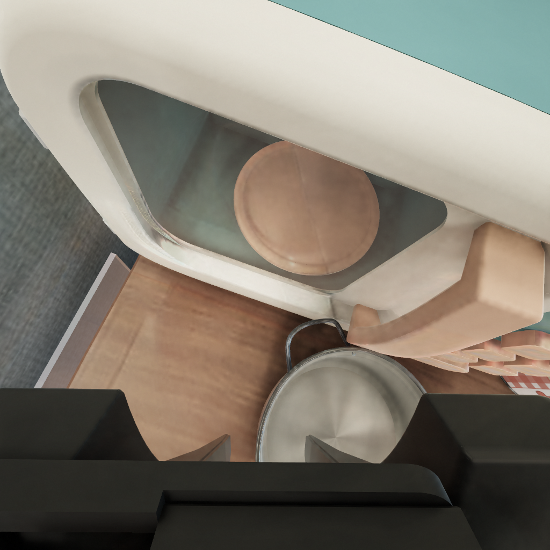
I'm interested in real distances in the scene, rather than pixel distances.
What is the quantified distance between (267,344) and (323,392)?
4.3 centimetres

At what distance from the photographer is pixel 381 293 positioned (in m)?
0.15

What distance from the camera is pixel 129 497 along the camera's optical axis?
0.097ft

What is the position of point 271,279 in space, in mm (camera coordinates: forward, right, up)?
(180, -2, -2)

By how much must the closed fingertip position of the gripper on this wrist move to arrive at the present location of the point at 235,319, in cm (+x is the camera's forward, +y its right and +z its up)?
(5.1, -2.1, 4.8)

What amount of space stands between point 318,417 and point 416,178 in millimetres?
159

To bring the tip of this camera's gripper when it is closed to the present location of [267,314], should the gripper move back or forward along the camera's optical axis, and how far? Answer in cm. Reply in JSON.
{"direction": "forward", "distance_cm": 5.5}

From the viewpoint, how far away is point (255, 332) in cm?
19.4

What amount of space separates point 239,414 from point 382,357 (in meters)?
0.09

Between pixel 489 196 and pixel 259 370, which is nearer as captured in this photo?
pixel 489 196

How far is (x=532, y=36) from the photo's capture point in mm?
62

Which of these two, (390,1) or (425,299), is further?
(425,299)

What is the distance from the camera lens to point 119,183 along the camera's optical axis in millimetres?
109

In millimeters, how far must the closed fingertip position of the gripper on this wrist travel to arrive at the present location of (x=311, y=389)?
52

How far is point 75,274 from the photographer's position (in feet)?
0.80

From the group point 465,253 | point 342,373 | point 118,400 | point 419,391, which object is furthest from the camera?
point 342,373

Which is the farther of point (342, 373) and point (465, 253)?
point (342, 373)

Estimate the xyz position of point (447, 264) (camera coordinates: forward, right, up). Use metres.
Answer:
(0.109, 0.059, 0.004)

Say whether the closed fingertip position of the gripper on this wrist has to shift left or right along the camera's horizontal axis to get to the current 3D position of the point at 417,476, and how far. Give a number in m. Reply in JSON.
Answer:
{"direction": "right", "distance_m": 0.018}

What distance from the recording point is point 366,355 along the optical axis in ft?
0.57

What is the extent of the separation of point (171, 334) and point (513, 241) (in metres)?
0.17

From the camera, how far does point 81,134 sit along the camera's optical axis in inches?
3.29

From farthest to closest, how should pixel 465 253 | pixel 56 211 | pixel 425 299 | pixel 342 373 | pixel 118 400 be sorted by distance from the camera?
pixel 56 211, pixel 342 373, pixel 425 299, pixel 465 253, pixel 118 400

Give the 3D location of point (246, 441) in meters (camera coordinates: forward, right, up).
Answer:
(0.177, -0.016, -0.092)

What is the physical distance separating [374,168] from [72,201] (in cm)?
23.1

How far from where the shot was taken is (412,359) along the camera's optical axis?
0.676 feet
